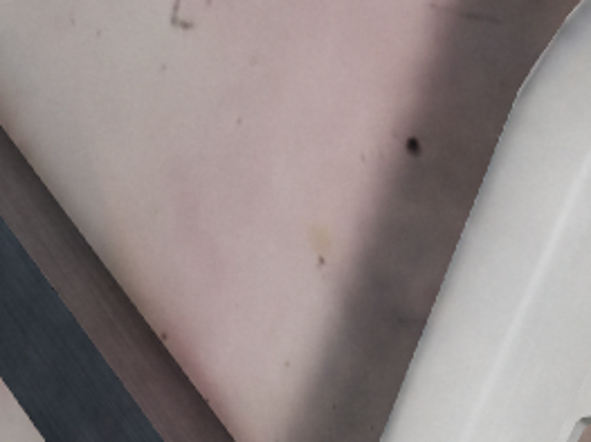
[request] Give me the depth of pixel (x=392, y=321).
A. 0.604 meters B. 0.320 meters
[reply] B. 0.320 meters
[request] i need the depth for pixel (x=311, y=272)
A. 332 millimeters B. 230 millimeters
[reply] A. 332 millimeters
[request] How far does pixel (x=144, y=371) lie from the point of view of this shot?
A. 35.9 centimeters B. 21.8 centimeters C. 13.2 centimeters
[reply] A. 35.9 centimeters
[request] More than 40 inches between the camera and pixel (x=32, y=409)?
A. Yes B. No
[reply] B. No
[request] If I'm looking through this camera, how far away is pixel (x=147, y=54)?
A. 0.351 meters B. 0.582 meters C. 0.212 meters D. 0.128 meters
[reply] A. 0.351 meters
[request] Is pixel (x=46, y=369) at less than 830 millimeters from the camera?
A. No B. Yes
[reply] B. Yes
